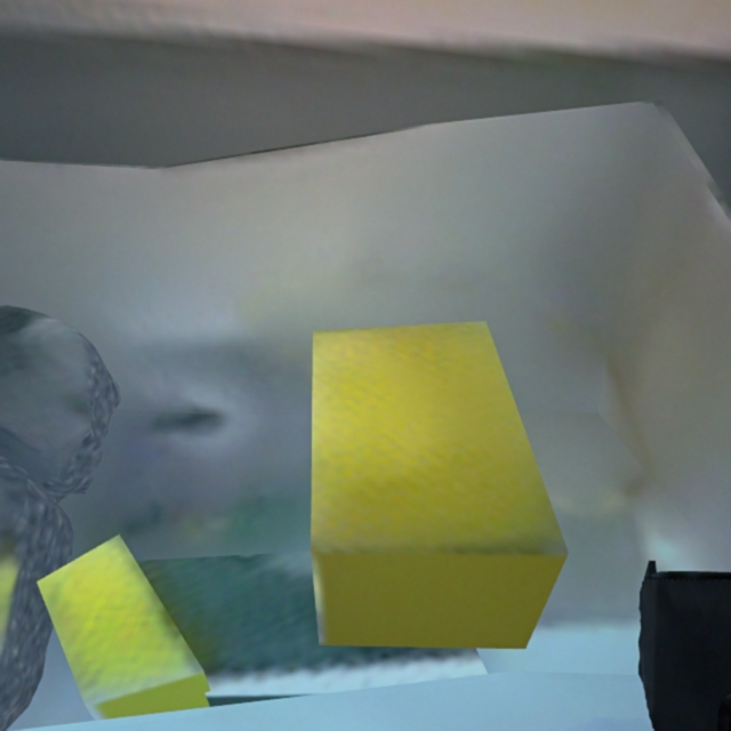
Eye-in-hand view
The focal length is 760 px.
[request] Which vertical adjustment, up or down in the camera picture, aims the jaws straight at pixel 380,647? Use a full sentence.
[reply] To line up on pixel 380,647, the camera view shows the gripper should go down.
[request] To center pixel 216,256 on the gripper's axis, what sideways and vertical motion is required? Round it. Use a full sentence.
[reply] The end effector points straight at pixel 216,256 after shifting 0.04 m left and 0.05 m up.
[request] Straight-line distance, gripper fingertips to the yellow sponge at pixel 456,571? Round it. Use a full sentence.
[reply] Measured from the fingertips, the yellow sponge at pixel 456,571 is 0.10 m away.
